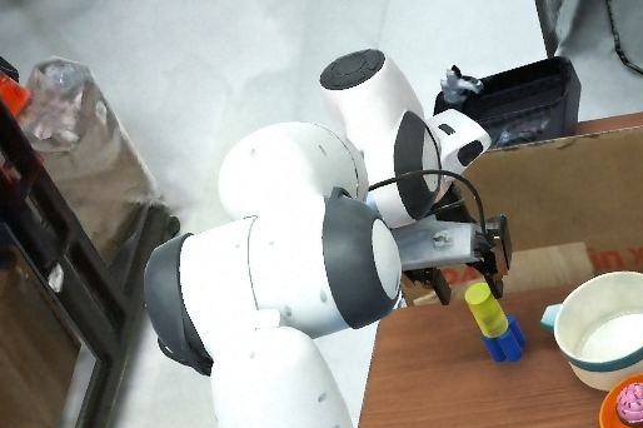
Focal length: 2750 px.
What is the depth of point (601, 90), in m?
4.376
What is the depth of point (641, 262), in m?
3.037
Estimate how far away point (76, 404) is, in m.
4.334
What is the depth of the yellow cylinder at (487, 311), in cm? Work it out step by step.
Real size ≈ 6.4 cm
Edges: (473, 284), (499, 335)
Size in pixels = √((499 − 473)² + (335 − 284)²) = 57 px
Depth = focal length × real size / size in pixels = 2750 × 6.4 / 57 = 308.8 cm
